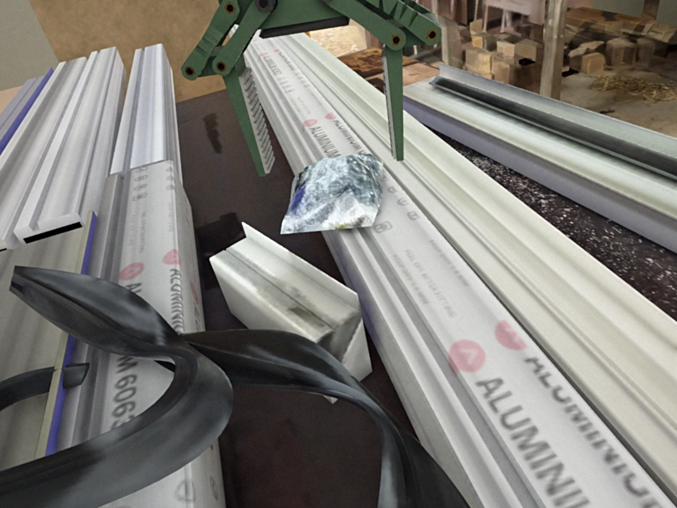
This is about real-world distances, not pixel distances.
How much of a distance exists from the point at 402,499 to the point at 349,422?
0.368ft

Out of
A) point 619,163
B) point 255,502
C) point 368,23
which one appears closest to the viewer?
point 255,502

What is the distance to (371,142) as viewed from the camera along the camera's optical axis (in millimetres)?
421

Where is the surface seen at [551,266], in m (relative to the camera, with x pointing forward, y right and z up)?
(0.258, 0.112, -0.007)

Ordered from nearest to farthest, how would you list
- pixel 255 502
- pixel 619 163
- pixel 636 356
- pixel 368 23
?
pixel 636 356, pixel 255 502, pixel 368 23, pixel 619 163

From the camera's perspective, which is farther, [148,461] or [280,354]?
[280,354]

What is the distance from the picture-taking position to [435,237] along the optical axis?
28.8 cm

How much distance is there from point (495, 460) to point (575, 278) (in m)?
0.11

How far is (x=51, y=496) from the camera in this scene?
13.7 centimetres

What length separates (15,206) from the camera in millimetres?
429

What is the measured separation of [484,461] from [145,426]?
11.6 centimetres

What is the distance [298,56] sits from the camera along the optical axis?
0.70m

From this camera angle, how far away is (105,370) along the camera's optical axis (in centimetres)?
24.4

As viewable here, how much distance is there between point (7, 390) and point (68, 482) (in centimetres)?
11.5

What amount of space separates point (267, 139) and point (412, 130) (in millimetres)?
145

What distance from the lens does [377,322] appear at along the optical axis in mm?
261

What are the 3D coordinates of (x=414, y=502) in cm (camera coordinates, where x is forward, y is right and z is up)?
(14.5, 2.2, -7.3)

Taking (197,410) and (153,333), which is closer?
(197,410)

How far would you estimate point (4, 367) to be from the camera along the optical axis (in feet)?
0.87

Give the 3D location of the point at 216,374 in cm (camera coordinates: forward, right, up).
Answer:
(18.2, -4.5, -4.5)

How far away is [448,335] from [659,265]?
0.18 m

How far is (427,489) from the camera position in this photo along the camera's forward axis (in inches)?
5.89

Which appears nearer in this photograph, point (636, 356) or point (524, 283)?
point (636, 356)
